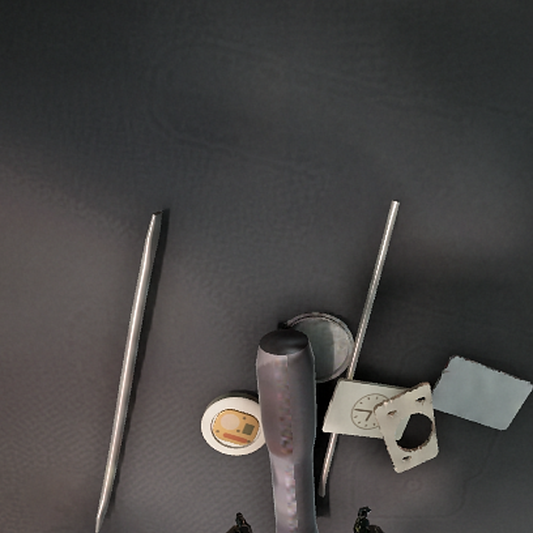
* **estimated width of the beige plate at (427,450) (centimetres):** 1.8
* **camera range to the rectangular clock-face plate at (350,409) (centimetres):** 16.3
